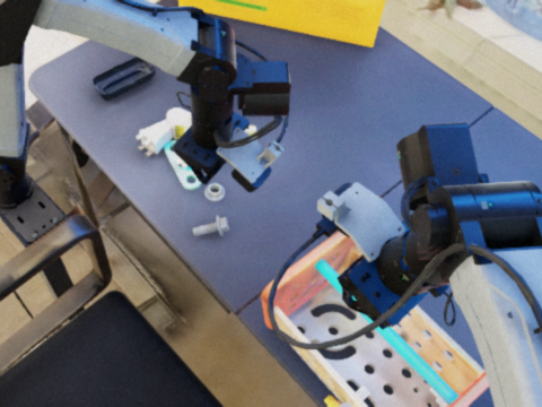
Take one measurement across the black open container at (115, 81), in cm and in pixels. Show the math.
True span ≈ 10.8 cm
Opposite edges: (97, 91), (148, 65)
Span in the image = √((148 - 97)² + (91 - 65)²) = 57 px
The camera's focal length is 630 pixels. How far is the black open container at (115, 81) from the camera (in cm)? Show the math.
Depth = focal length × true span / span in the image = 630 × 10.8 / 57 = 119.4 cm
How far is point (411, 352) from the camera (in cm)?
73.5
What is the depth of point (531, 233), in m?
0.444
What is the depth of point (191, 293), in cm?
168.9
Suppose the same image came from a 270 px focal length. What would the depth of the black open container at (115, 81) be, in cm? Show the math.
Depth = focal length × true span / span in the image = 270 × 10.8 / 57 = 51.2 cm
